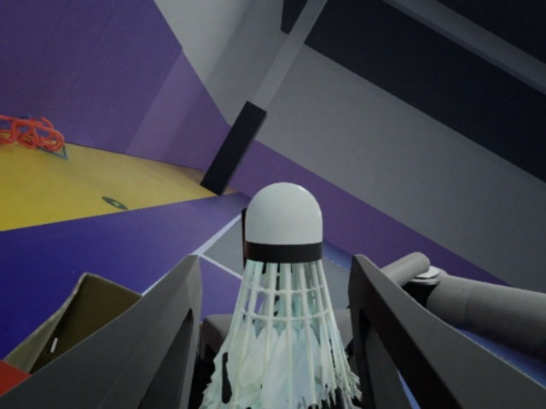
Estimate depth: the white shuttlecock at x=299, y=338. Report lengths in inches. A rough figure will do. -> 5
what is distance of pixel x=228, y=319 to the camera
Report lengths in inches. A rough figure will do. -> 8
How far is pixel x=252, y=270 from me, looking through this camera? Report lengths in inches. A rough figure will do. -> 5
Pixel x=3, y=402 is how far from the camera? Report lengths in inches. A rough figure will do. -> 2
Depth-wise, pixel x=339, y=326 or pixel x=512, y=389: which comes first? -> pixel x=512, y=389
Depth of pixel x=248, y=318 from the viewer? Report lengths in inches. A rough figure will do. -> 5
